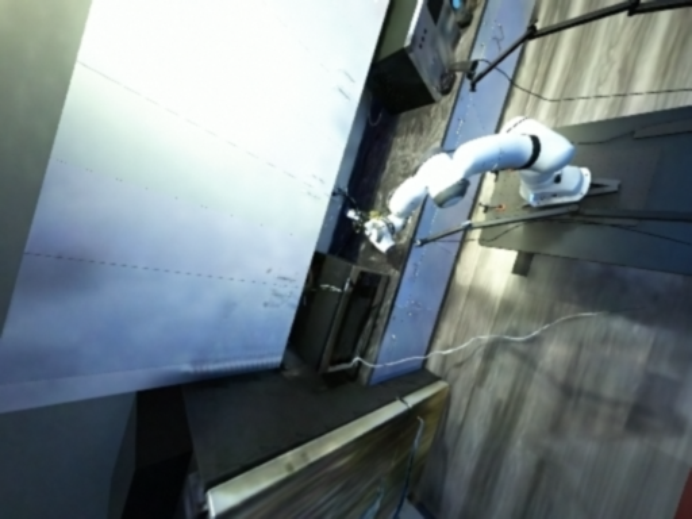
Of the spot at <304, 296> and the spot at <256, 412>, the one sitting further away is the spot at <304, 296>.
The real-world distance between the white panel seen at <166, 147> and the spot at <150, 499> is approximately 111.0 centimeters.
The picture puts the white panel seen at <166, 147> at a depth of 73.3 centimeters.
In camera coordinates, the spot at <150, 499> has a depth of 67.1 centimeters.
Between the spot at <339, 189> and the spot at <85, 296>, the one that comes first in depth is the spot at <85, 296>.
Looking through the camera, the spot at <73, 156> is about 61.1 centimeters away.
